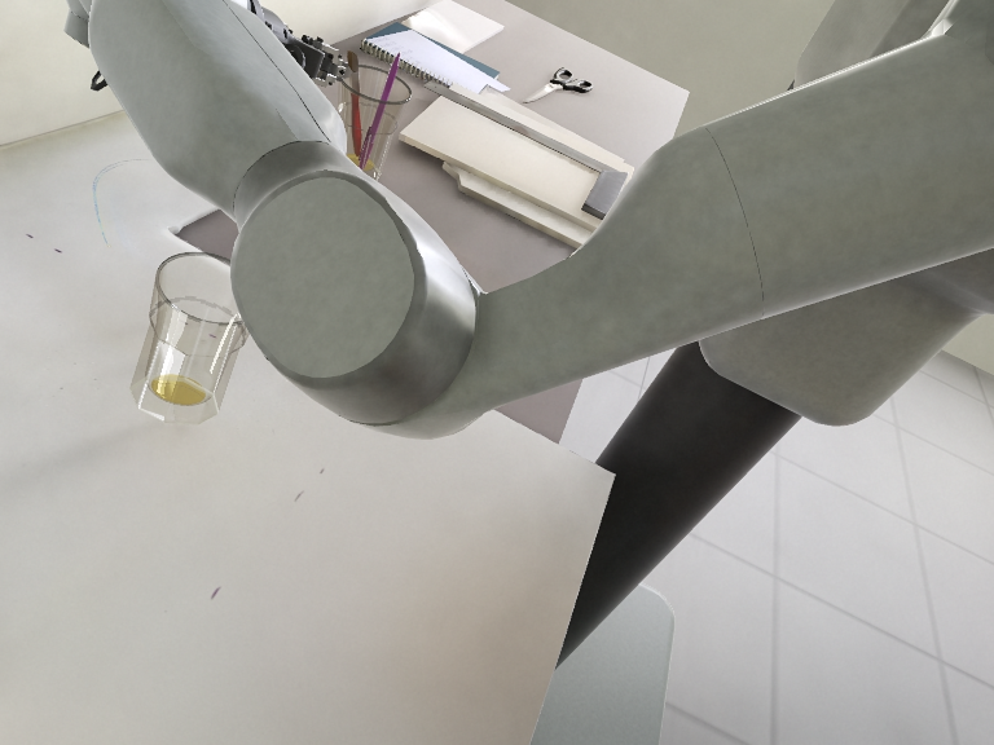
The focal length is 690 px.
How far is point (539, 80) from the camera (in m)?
1.340
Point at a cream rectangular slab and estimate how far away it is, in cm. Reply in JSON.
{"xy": [561, 180], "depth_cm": 103.0}
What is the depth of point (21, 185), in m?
0.665
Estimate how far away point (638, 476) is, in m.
0.703
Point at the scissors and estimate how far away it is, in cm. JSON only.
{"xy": [571, 86], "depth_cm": 134.9}
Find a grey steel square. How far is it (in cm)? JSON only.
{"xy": [603, 189], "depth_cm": 103.3}
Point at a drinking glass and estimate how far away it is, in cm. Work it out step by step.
Location: (197, 355)
Edges: (175, 423), (214, 253)
Size in the image = sqrt((214 - 175)**2 + (423 - 253)**2) = 174 px
Real size ~ 14.0 cm
Depth = focal length * real size / size in the image = 690 * 14.0 / 174 = 55.5 cm
